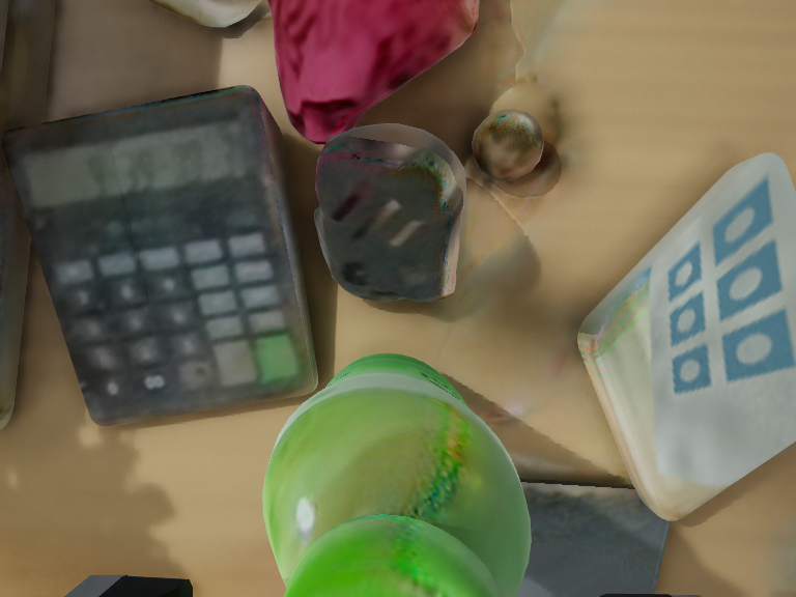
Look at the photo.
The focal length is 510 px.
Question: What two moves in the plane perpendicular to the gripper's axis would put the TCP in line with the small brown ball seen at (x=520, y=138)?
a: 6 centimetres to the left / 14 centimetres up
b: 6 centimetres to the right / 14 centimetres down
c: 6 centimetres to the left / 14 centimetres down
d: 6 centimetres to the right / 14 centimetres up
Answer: d

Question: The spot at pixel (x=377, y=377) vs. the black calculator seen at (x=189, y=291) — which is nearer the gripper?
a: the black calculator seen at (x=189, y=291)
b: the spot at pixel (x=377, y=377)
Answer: b

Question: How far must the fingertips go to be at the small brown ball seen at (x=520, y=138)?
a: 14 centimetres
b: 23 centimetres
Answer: b

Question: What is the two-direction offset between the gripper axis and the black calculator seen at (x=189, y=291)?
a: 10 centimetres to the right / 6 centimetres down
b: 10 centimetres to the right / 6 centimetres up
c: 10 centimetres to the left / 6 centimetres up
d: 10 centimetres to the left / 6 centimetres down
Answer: c

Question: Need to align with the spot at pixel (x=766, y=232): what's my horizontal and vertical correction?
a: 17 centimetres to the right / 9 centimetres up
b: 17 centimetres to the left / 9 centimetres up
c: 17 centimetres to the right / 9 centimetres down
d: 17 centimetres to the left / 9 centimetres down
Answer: a

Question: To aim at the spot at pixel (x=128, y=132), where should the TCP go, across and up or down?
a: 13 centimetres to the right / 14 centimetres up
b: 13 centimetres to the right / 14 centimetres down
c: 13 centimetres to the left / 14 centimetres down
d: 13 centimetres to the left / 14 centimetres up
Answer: d

